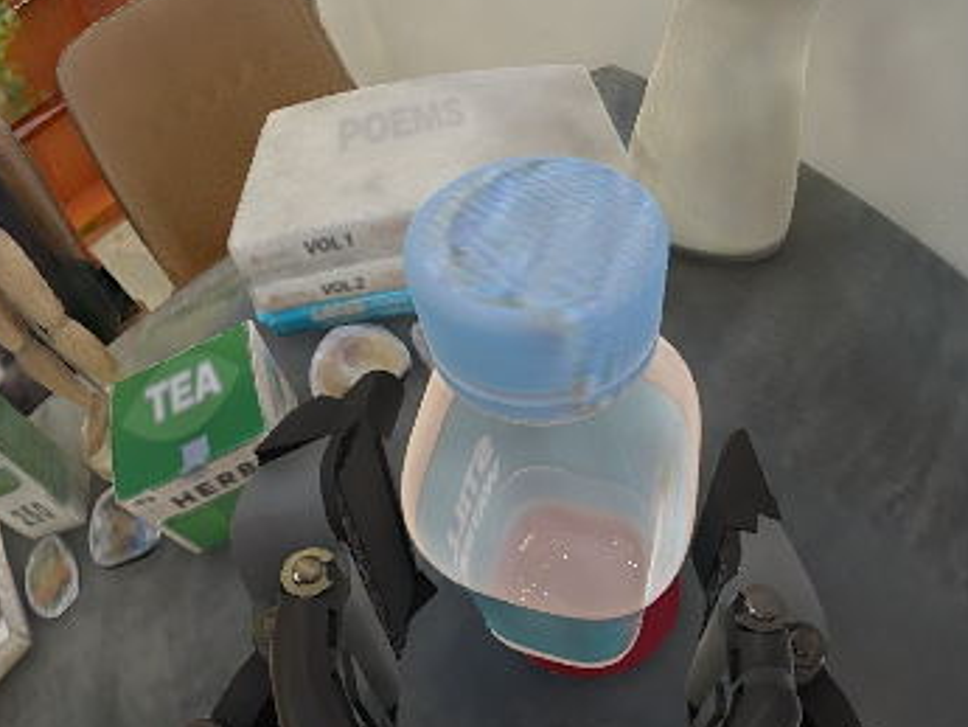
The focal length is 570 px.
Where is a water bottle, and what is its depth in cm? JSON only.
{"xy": [556, 531], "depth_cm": 8.3}
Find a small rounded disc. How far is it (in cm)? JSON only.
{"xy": [57, 562], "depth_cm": 25.6}
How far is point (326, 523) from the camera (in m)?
0.083
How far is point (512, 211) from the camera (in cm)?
6.3
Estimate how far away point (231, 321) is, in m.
0.348
